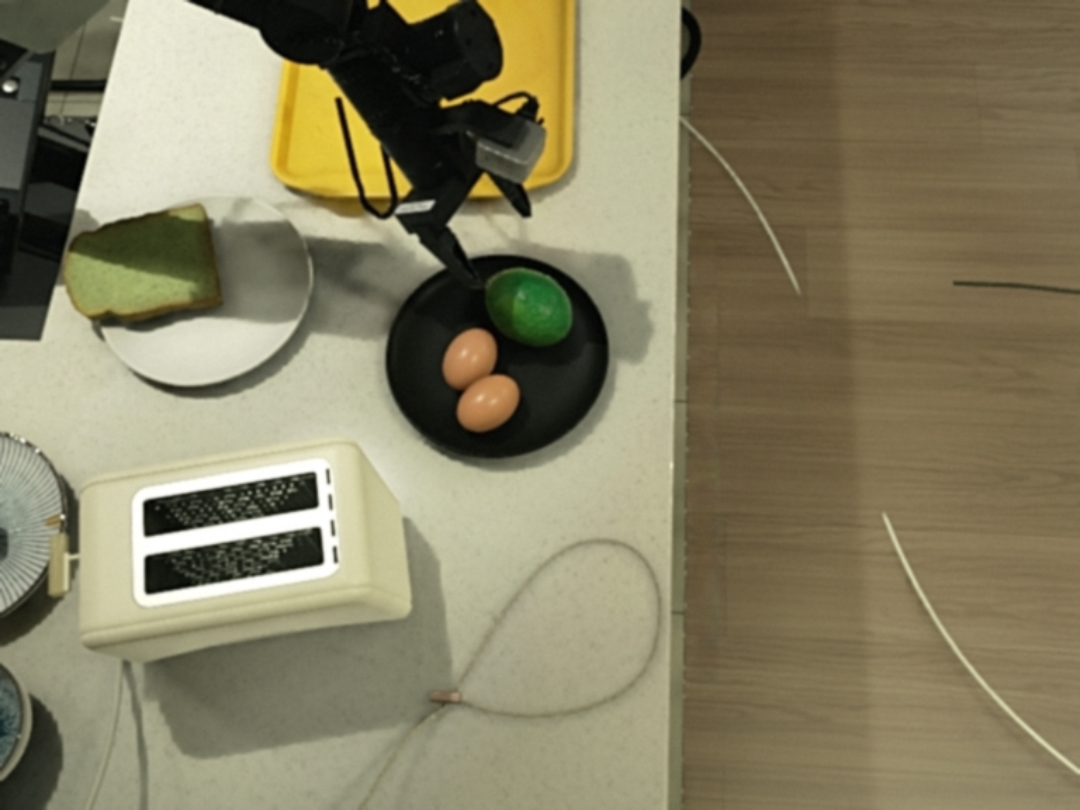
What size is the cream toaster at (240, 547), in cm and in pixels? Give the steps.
Actual size ≈ 26.2 cm
Edge pixels: (49, 580), (401, 521)
Size in pixels = √((401 − 49)² + (580 − 521)²) = 357 px
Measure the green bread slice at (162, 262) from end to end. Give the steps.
Actual size ≈ 13.7 cm
Edge pixels: (64, 281), (216, 253)
Size in pixels = √((216 − 64)² + (281 − 253)²) = 155 px
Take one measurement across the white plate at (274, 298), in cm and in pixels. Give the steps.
Actual size ≈ 20.0 cm
Edge pixels: (166, 383), (262, 202)
Size in pixels = √((262 − 166)² + (383 − 202)²) = 205 px
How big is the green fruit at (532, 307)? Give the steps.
Actual size ≈ 7.5 cm
Edge pixels: (486, 307), (570, 307)
Size in pixels = 570 − 486 = 84 px
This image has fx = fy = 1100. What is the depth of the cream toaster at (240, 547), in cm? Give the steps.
Depth = focal length × actual size / size in pixels = 1100 × 26.2 / 357 = 80.7 cm
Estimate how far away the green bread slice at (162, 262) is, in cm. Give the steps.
Depth = focal length × actual size / size in pixels = 1100 × 13.7 / 155 = 97.2 cm
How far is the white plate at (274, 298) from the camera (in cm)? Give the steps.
Depth = focal length × actual size / size in pixels = 1100 × 20.0 / 205 = 107.3 cm
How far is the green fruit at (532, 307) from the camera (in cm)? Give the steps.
Depth = focal length × actual size / size in pixels = 1100 × 7.5 / 84 = 98.2 cm
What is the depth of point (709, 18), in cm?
221.6
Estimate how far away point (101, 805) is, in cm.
87.3
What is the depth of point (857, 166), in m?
2.066
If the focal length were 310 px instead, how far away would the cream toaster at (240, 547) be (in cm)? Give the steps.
Depth = focal length × actual size / size in pixels = 310 × 26.2 / 357 = 22.8 cm
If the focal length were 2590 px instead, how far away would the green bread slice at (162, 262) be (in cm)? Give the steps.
Depth = focal length × actual size / size in pixels = 2590 × 13.7 / 155 = 228.9 cm
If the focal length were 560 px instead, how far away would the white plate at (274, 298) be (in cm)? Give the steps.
Depth = focal length × actual size / size in pixels = 560 × 20.0 / 205 = 54.6 cm
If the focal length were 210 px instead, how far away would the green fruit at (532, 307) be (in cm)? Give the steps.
Depth = focal length × actual size / size in pixels = 210 × 7.5 / 84 = 18.8 cm
